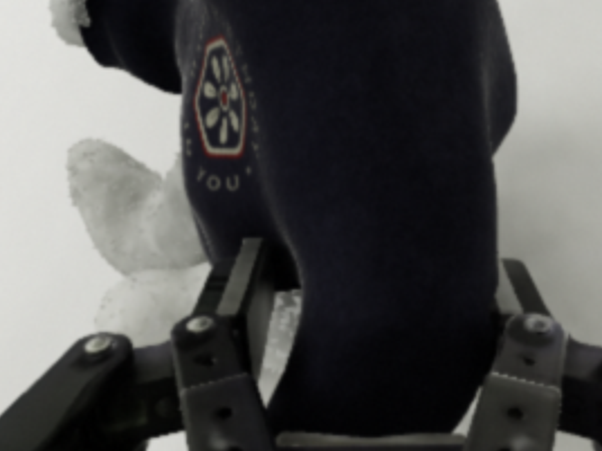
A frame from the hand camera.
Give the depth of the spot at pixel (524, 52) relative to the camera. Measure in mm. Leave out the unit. 241
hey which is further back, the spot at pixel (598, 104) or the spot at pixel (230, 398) spot at pixel (598, 104)
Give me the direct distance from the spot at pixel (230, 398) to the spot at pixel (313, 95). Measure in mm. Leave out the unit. 62
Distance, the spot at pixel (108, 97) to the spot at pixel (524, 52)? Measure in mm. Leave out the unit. 337
